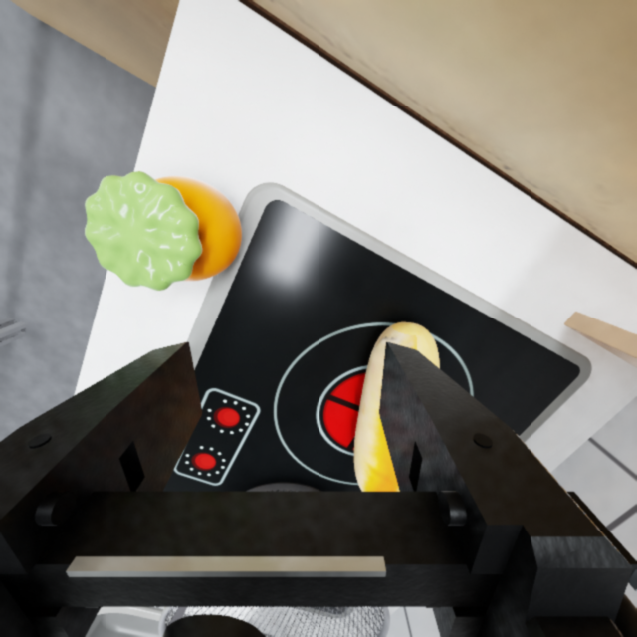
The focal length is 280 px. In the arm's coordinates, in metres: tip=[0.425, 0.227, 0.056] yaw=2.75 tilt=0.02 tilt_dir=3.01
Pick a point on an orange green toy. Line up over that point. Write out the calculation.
Orange green toy: at (192, 219)
Spot straight below the gripper: (298, 307)
Offset right in the picture ~ -0.028 m
Offset up in the picture ~ 0.045 m
Picture right, in the arm's axes = (cos(yaw), sin(yaw)) = (cos(2.75), sin(2.75)) = (-0.924, 0.382)
Picture up, in the arm's axes = (-sin(yaw), cos(yaw)) = (-0.382, -0.924)
Move = offset right * picture right + offset up * picture up = -0.028 * (-0.924, 0.382) + 0.045 * (-0.382, -0.924) = (0.009, -0.052) m
Goal = tip + move = (0.425, 0.227) + (0.009, -0.052) = (0.434, 0.175) m
Length of the move = sqrt(0.009**2 + (-0.052)**2) = 0.053 m
Lined up before moving (within 0.02 m)? 0.053 >= 0.02, so no
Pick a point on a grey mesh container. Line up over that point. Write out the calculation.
Grey mesh container: at (386, 617)
Spot straight below the gripper: (298, 307)
Offset right in the picture ~ 0.045 m
Offset up in the picture ~ -0.151 m
Picture right, in the arm's axes = (cos(yaw), sin(yaw)) = (cos(2.75), sin(2.75)) = (-0.924, 0.382)
Picture up, in the arm's axes = (-sin(yaw), cos(yaw)) = (-0.382, -0.924)
Move = offset right * picture right + offset up * picture up = 0.045 * (-0.924, 0.382) + (-0.151) * (-0.382, -0.924) = (0.016, 0.157) m
Goal = tip + move = (0.425, 0.227) + (0.016, 0.157) = (0.441, 0.384) m
Length of the move = sqrt(0.016**2 + 0.157**2) = 0.158 m
Lined up before moving (within 0.02 m)? 0.158 >= 0.02, so no
